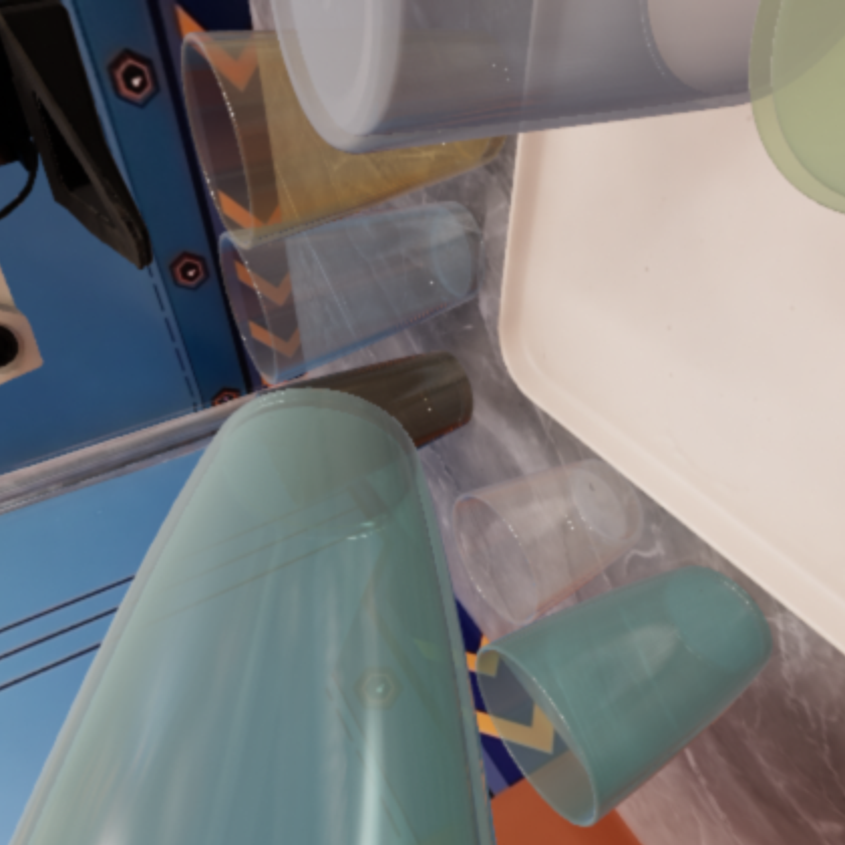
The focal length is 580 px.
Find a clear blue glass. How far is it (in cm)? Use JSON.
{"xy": [359, 268], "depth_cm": 30.6}
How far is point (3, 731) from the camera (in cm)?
55.8
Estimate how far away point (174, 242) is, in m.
0.680
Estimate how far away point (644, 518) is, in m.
0.306
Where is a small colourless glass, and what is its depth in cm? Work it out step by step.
Position in the image: (542, 552)
Endpoints: (511, 479), (587, 582)
Apparent size = sqrt((587 - 511)^2 + (582 - 479)^2) = 128 px
Actual size ≈ 6.3 cm
Depth = focal length * actual size / apparent size = 580 * 6.3 / 128 = 28.5 cm
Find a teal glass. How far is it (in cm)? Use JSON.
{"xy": [624, 689], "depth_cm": 22.5}
